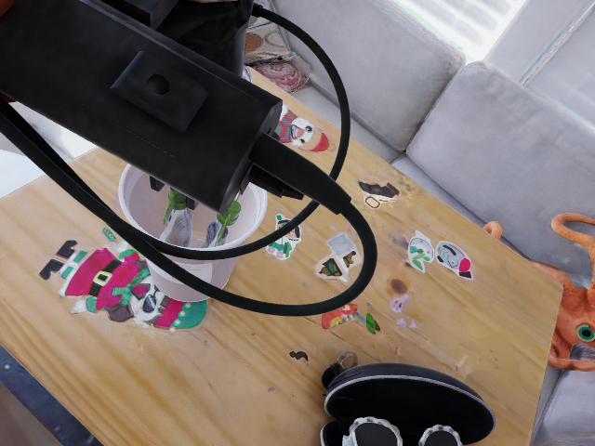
* **point (61, 313) camera depth (inches):** 14.1
* **which nearer point (368, 192) vs point (218, 161):** point (218, 161)
* **point (88, 264) z-depth (inches):** 15.3
* **point (251, 443) vs point (146, 282) farther:** point (146, 282)
* **3D dist point (368, 192) to point (61, 313) (inches):** 15.9
* **point (151, 343) camera range (inches):** 14.3
* **distance from point (251, 443) to point (88, 264) (inches):** 9.4
